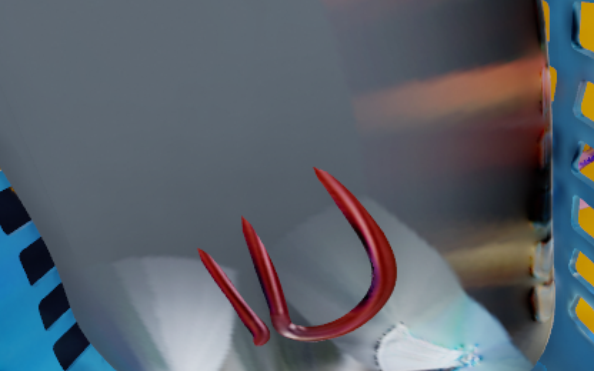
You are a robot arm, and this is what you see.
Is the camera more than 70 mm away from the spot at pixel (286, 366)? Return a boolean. true
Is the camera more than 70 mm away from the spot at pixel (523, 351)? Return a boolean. true
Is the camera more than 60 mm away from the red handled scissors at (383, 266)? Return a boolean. true
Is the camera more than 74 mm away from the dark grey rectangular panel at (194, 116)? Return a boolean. true
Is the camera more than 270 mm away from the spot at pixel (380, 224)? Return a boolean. false
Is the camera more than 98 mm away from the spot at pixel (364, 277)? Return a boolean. true
